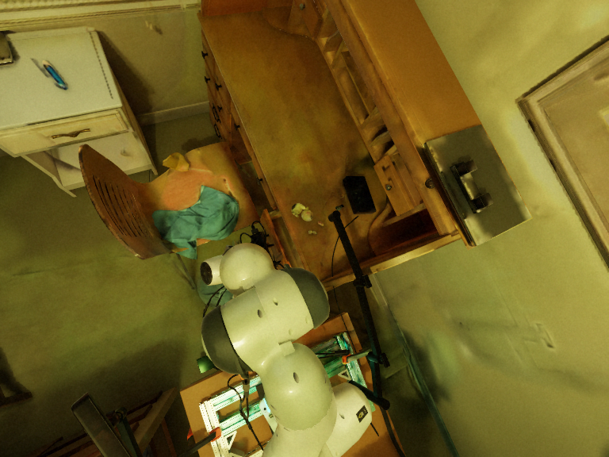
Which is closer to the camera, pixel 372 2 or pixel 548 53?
pixel 548 53

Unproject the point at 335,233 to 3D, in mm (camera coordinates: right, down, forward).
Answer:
(122, 20, 1129)

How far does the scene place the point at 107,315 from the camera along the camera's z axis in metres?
1.533

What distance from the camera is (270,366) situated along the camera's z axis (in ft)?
1.448

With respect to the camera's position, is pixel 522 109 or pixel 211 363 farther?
pixel 211 363

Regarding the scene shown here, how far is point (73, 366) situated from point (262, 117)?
152.7 centimetres

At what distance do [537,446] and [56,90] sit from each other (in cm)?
232.5

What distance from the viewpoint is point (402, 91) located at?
827 millimetres

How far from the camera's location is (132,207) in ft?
3.785

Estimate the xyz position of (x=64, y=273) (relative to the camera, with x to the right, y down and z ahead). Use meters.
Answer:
(-1.268, 0.237, 1.530)

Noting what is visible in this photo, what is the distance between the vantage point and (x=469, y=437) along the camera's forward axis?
157.6 cm

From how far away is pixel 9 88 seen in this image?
1034mm

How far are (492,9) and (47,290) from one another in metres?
2.169

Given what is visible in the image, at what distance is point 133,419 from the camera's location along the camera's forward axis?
1.139 metres

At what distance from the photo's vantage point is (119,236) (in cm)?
90.8

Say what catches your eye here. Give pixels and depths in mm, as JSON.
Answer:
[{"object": "chair", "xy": [113, 205], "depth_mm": 1013}, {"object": "grey rectangular slab", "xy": [458, 163], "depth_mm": 772}, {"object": "teal cloth", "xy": [217, 205], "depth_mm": 1362}]

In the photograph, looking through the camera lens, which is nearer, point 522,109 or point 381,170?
point 522,109

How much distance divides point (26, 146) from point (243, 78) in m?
0.887
